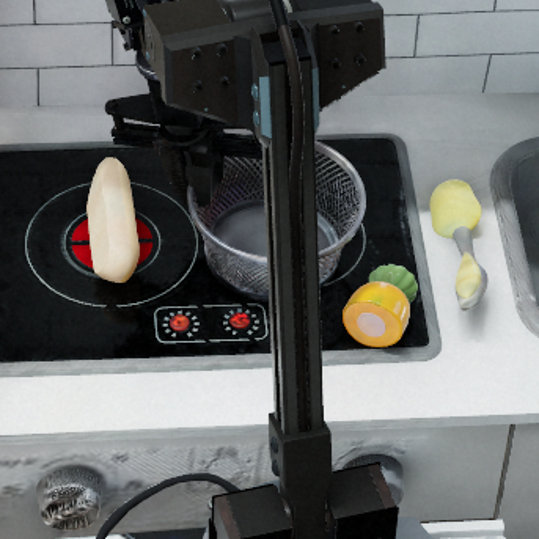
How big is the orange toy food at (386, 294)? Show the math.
Real span ≈ 5.3 cm
Edge pixels: (361, 344), (401, 265)
Span in the image = √((401 - 361)² + (344 - 265)²) = 89 px
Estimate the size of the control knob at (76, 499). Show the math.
Real span ≈ 3.7 cm
Edge pixels: (38, 499), (100, 499)
Span in the image = 100 - 38 = 62 px
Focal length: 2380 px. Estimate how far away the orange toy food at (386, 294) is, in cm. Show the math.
Depth = focal length · real span / span in the image = 2380 · 5.3 / 89 = 141.7 cm
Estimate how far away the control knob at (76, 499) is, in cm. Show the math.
Depth = focal length · real span / span in the image = 2380 · 3.7 / 62 = 142.0 cm
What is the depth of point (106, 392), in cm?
140.7
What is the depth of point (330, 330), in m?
1.443
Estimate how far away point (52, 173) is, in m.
1.522
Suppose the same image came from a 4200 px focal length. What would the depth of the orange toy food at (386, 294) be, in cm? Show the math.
Depth = focal length · real span / span in the image = 4200 · 5.3 / 89 = 250.1 cm
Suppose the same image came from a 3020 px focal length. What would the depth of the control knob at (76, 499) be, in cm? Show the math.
Depth = focal length · real span / span in the image = 3020 · 3.7 / 62 = 180.2 cm
